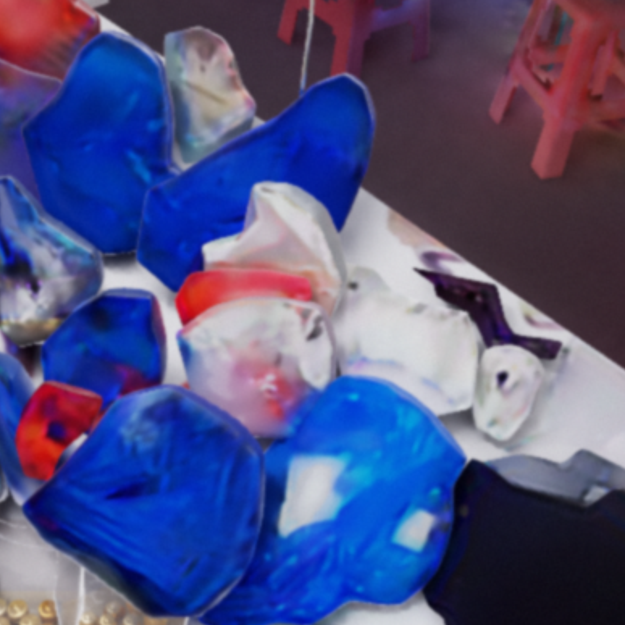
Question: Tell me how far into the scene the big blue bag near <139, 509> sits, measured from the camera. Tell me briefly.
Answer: About 36.0 inches from the camera.

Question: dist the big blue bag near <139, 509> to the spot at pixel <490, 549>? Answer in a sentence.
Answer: They're about 14.8 inches apart.

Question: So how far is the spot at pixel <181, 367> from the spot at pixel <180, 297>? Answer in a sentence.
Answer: I'd say 4.5 inches.

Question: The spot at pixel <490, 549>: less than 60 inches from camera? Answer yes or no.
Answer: Yes

